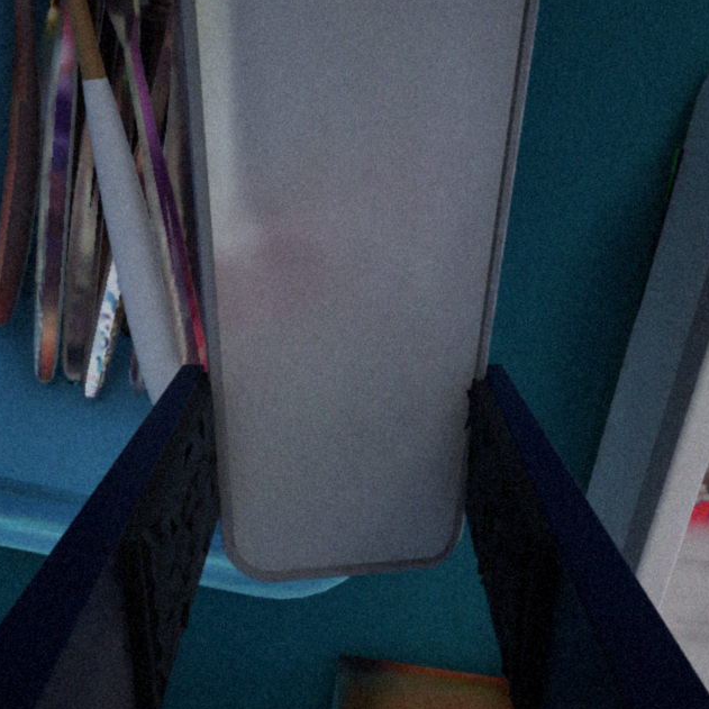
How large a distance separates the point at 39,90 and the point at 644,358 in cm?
23.3

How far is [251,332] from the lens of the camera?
4.93 inches

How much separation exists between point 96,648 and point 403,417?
66 mm

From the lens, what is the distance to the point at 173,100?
23.3cm

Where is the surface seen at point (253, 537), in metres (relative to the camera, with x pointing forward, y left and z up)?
(0.138, 0.018, -0.033)

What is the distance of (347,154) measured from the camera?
0.116 metres

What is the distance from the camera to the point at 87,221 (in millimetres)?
254

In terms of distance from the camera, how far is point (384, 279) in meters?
0.123

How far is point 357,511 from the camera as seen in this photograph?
137mm

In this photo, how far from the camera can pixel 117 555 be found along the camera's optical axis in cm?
8.4

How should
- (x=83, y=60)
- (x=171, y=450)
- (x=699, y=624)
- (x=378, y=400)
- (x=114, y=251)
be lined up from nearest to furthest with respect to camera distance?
1. (x=171, y=450)
2. (x=378, y=400)
3. (x=83, y=60)
4. (x=114, y=251)
5. (x=699, y=624)

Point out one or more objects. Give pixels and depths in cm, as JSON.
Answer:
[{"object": "reddish-brown toothbrush", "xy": [14, 272], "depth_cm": 25.7}]

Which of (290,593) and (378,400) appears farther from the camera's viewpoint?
(290,593)

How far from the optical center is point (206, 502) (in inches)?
4.80

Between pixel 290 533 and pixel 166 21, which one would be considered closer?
pixel 290 533

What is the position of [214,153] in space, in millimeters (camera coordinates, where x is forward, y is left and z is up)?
(116, 21, 30)

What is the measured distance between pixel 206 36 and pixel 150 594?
0.249 feet

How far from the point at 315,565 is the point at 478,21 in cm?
9.4
